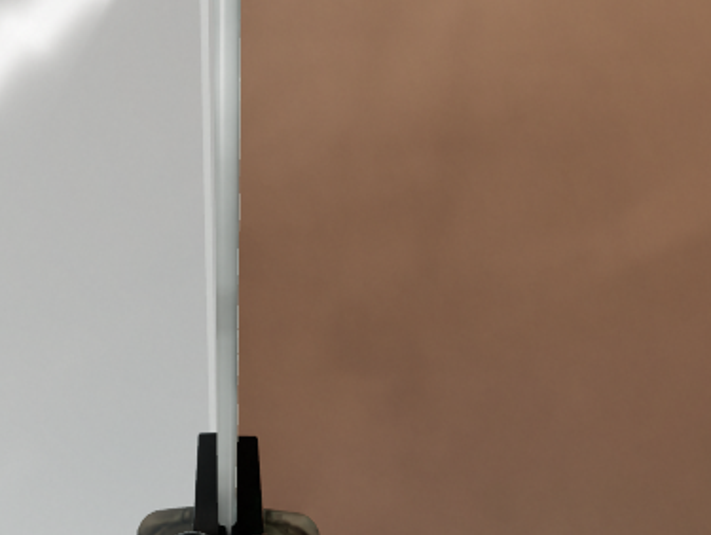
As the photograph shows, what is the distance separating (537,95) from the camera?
210mm

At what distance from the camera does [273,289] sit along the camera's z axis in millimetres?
226

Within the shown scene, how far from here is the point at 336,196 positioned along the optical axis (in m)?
0.216

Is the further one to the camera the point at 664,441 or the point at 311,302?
the point at 664,441

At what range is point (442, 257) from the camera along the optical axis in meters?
0.226

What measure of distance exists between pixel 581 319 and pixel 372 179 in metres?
0.083

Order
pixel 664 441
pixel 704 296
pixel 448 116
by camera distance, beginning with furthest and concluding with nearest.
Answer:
1. pixel 664 441
2. pixel 704 296
3. pixel 448 116

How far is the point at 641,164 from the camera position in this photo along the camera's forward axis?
0.220 metres

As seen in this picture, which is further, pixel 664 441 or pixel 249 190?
pixel 664 441

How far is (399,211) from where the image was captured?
21.9cm

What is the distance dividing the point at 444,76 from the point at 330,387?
0.107 meters

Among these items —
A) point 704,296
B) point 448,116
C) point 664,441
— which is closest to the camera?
point 448,116

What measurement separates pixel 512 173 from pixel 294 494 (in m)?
0.140

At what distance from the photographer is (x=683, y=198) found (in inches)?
8.83

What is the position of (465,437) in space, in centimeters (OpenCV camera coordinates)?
(3.9, 6.2, 25.2)

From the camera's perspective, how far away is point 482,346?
23.9cm

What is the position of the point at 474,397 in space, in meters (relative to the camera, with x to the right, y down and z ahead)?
(0.040, 0.046, 0.246)

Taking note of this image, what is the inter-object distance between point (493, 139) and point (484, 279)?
0.044 m

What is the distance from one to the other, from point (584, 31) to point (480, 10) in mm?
28

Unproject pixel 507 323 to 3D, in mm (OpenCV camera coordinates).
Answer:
(48, 20, 236)

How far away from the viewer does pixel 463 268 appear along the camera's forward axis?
228mm
